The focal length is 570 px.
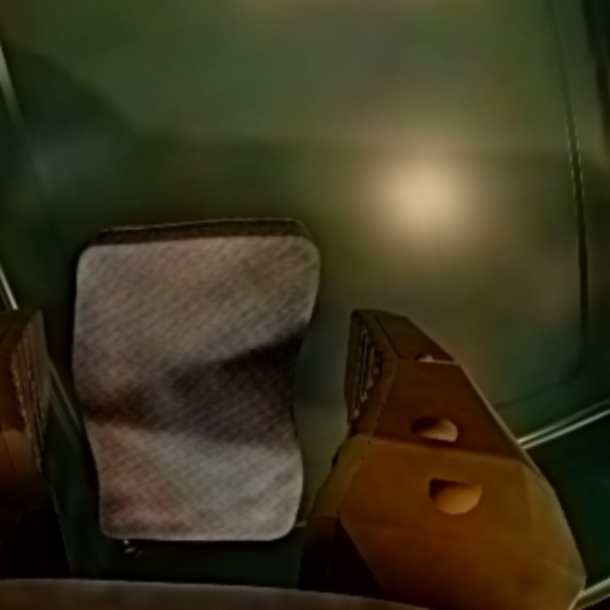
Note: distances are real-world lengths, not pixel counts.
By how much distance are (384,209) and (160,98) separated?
78 millimetres

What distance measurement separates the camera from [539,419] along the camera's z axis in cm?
22.6

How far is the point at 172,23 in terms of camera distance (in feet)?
0.485

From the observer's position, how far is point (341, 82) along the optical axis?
16.2 cm

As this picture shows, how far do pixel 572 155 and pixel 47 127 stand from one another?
0.580 feet

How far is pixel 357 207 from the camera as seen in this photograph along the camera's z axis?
0.178 m

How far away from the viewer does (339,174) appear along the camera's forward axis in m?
0.173

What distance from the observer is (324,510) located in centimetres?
6.7

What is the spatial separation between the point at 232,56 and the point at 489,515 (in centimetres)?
14.0

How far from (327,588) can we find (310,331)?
126mm

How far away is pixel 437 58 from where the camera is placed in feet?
0.536

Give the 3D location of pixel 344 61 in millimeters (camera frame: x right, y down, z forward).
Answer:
(14, -72, 160)

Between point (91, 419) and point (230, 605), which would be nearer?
point (230, 605)

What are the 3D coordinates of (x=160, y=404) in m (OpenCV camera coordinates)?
(-0.043, 0.031, 0.167)

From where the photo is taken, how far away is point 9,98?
149 millimetres
